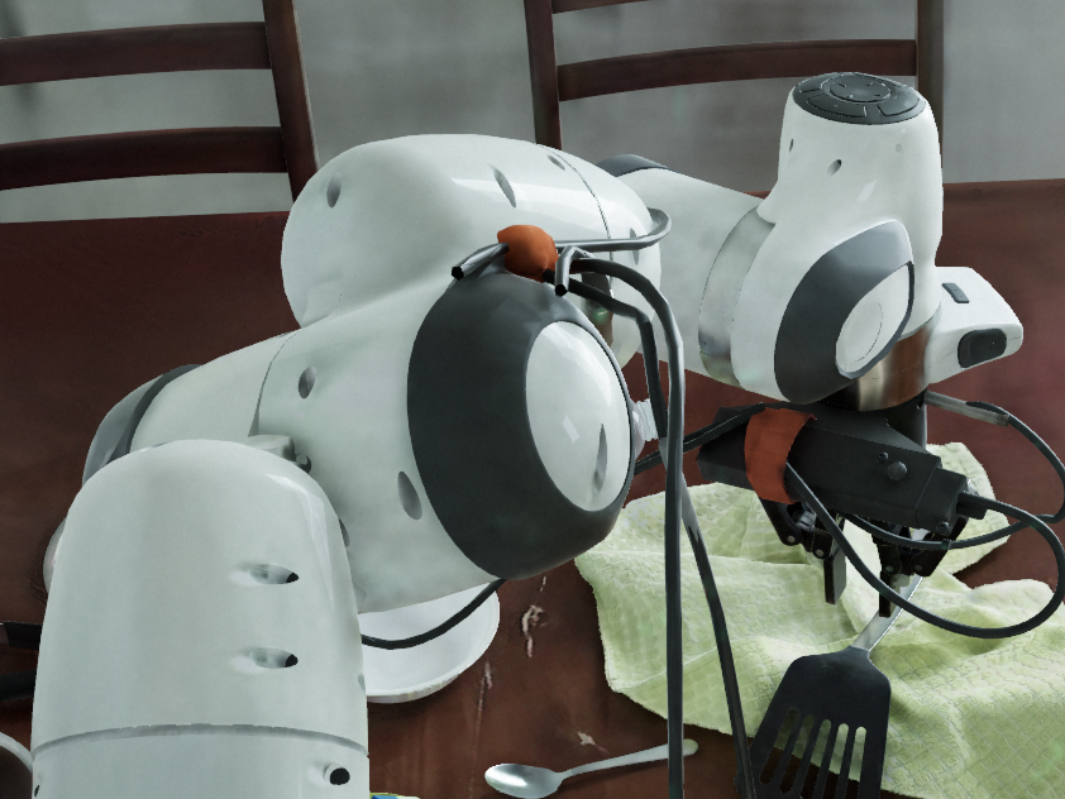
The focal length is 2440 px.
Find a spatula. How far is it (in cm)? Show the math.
Position in the image: (834, 684)
Edges: (767, 708), (887, 722)
Size in pixels = √((887 − 767)² + (722 − 708)²) = 121 px
Actual size ≈ 7.3 cm
Distance from the camera = focal length × actual size ÷ size in pixels = 2440 × 7.3 ÷ 121 = 147.2 cm
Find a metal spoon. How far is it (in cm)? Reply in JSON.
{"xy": [521, 775], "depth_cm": 148.4}
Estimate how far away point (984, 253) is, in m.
1.880
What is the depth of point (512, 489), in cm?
83.3
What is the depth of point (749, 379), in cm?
123.0
